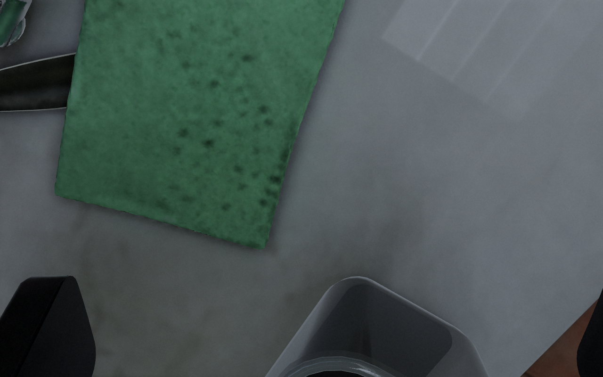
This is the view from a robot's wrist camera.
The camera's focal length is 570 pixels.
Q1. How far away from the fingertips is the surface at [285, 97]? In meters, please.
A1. 0.073 m

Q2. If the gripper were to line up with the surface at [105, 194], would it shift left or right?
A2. left

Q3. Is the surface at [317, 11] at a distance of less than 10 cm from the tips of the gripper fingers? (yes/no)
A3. yes

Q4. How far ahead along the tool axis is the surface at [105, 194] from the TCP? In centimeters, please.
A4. 6.6 cm

